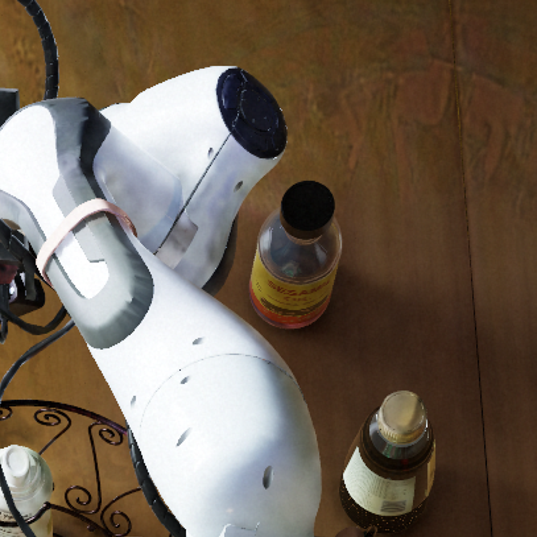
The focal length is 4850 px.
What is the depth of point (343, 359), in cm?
364.0
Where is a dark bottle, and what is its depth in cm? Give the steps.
Position in the image: (378, 483)
Opposite edges: (345, 460), (432, 482)
Apparent size = √((432 − 345)² + (482 − 460)²) = 90 px
Physical size ≈ 6.5 cm
Depth = focal length × physical size ÷ apparent size = 4850 × 6.5 ÷ 90 = 350.3 cm
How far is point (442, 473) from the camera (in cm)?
361.3
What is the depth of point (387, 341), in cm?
364.3
